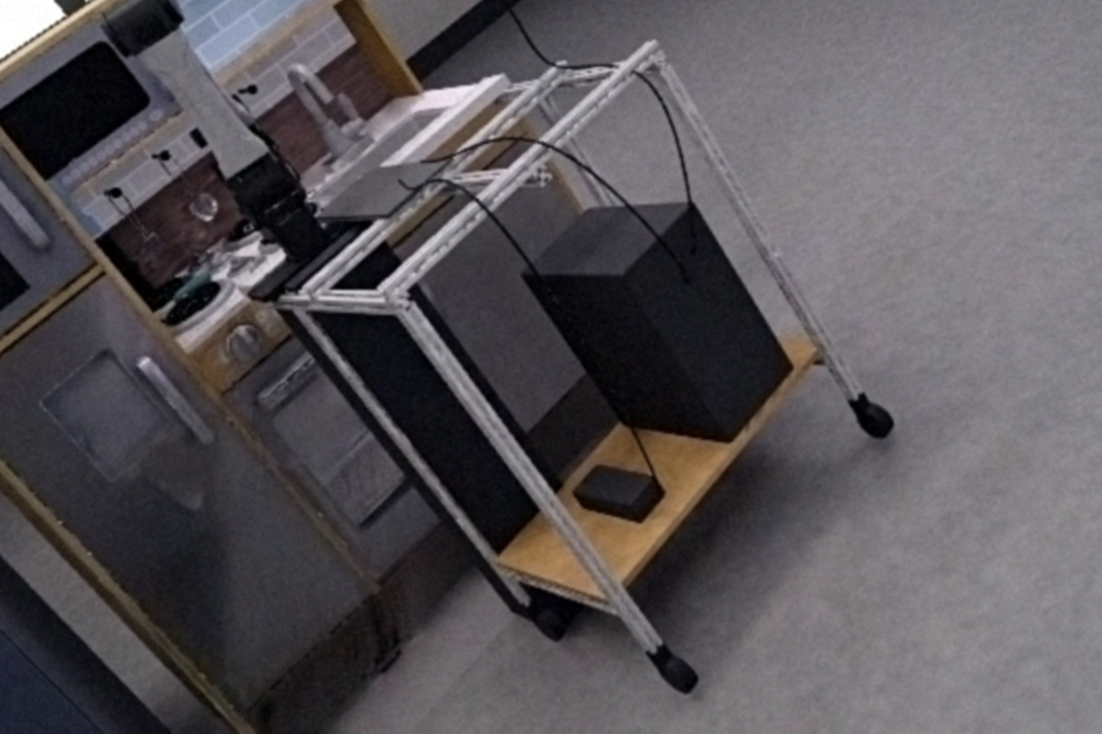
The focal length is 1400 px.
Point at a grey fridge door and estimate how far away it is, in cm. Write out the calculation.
Pixel: (240, 601)
Opposite edges: (27, 335), (298, 660)
Size in pixels = √((298 − 27)² + (660 − 335)²) = 423 px
Physical size ≈ 65.0 cm
Depth = focal length × physical size ÷ size in pixels = 1400 × 65.0 ÷ 423 = 215.1 cm
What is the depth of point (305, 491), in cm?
217.3
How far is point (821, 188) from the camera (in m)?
2.851
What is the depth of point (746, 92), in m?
3.529
